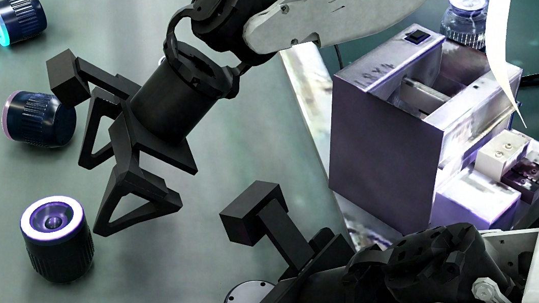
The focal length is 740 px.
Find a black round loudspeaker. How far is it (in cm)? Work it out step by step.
Pixel: (68, 244)
Edges: (45, 197), (70, 281)
Apparent size = sqrt((70 - 45)^2 + (281 - 197)^2) = 88 px
Real size: about 8.1 cm
Distance from the camera = focal length * real size / apparent size = 740 * 8.1 / 88 = 68.1 cm
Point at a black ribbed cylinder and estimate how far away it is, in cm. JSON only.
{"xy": [25, 18], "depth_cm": 98.6}
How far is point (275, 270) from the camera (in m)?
0.698
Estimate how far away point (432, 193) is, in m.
0.653
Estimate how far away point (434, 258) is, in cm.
41.3
